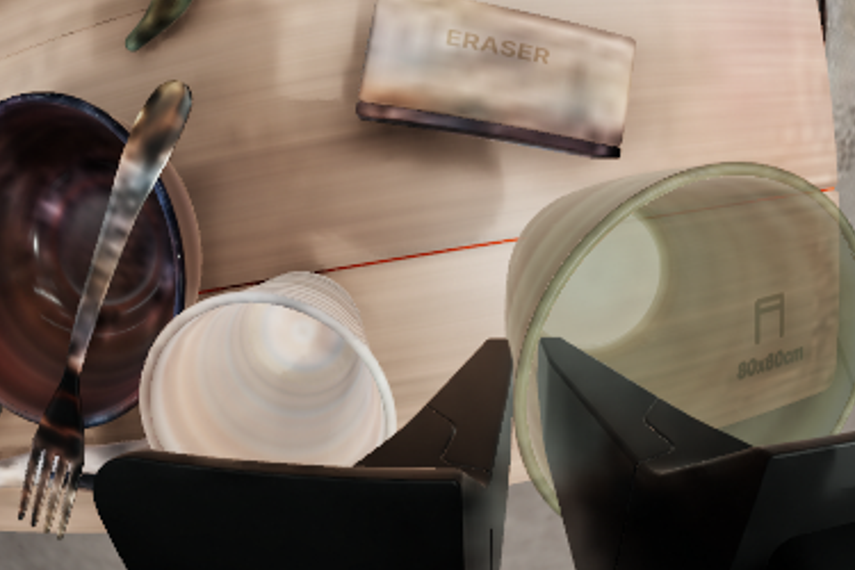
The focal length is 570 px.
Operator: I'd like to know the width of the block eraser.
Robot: Close to 6.0 cm.
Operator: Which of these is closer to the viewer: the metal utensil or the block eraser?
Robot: Closer: the metal utensil
